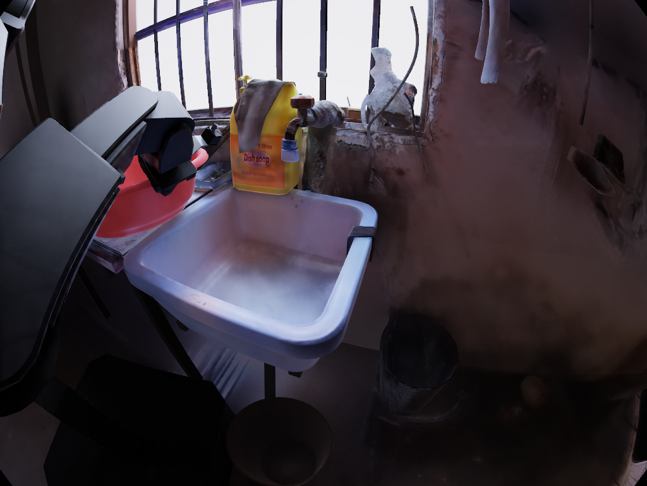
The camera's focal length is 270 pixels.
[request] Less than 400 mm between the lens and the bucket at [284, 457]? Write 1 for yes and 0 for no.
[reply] 0
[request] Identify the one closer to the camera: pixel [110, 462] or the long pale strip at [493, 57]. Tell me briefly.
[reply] Should be the long pale strip at [493, 57].
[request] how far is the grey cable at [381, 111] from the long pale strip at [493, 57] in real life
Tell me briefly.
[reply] Close to 308 mm.
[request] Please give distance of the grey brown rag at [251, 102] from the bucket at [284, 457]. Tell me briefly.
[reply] Looks like 1096 mm.
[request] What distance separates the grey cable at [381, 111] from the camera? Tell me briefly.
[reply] Roughly 598 mm.
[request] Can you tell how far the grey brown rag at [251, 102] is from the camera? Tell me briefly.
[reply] It's about 597 mm away.
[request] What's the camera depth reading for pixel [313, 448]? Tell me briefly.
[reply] 745 mm from the camera.
